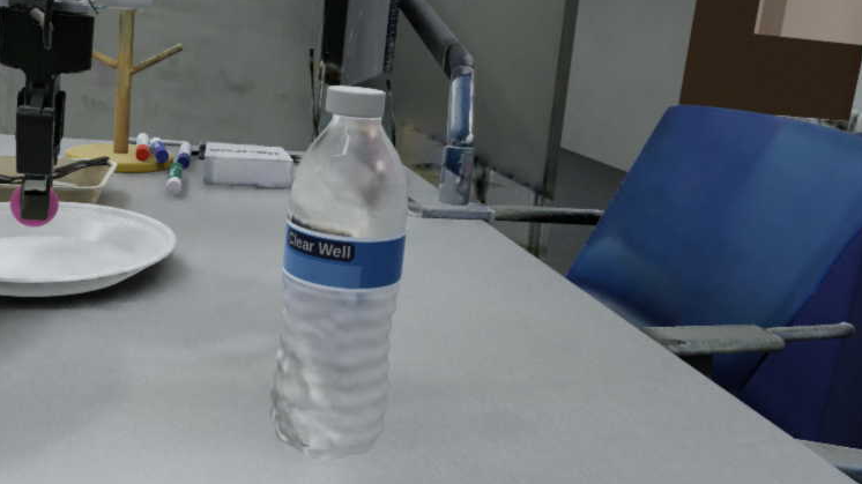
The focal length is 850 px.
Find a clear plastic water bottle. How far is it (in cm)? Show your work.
Pixel: (366, 243)
Edges: (283, 282), (398, 293)
Span in the image = √((398 − 283)² + (293 − 282)²) = 116 px
Actual span ≈ 5.9 cm
Distance = focal length × actual span / span in the image = 850 × 5.9 / 116 = 43.2 cm
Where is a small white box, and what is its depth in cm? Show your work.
Pixel: (264, 165)
Edges: (204, 163), (292, 168)
Span in the image = √((292 − 204)² + (168 − 163)²) = 88 px
Actual span ≈ 11.1 cm
Distance = focal length × actual span / span in the image = 850 × 11.1 / 88 = 107.2 cm
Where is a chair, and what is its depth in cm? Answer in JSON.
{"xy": [706, 295], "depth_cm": 113.5}
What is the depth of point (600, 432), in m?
0.508
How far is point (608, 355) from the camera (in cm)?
63.2
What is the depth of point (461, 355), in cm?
60.5
